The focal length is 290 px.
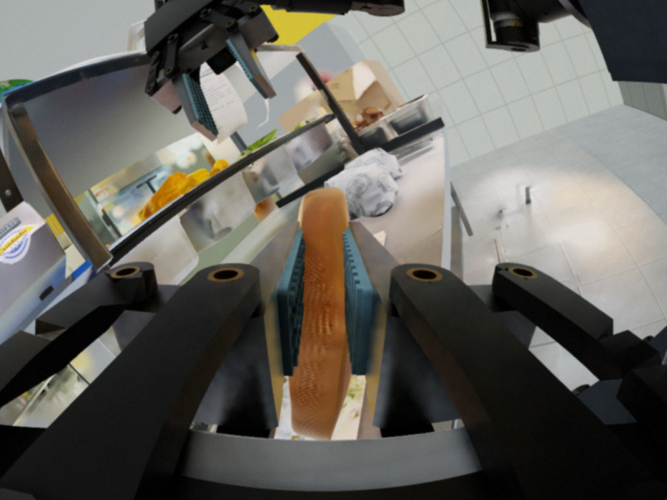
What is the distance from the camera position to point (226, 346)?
0.031 meters

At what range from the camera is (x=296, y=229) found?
0.100 meters

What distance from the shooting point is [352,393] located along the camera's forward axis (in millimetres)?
200

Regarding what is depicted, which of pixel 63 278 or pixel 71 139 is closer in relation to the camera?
pixel 63 278

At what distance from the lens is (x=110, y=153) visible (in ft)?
1.740

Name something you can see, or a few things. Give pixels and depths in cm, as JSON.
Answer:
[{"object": "steel pan", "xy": [408, 115], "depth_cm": 84.5}]

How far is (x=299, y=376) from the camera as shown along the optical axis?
0.283ft

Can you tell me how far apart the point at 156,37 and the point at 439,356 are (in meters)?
0.306

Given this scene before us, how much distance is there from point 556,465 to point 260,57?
85.3cm

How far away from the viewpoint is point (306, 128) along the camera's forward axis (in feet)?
2.469

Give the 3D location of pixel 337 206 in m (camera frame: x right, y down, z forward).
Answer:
(0.002, -0.016, 0.108)

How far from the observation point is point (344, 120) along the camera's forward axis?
0.898 metres

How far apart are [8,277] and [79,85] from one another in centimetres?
27.7

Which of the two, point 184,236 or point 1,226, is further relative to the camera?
point 184,236

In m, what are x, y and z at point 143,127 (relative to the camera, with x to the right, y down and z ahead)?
(-0.450, -0.294, 0.556)

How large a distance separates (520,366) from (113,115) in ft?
2.057

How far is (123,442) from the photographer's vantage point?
0.045 ft

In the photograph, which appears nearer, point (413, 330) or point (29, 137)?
point (413, 330)
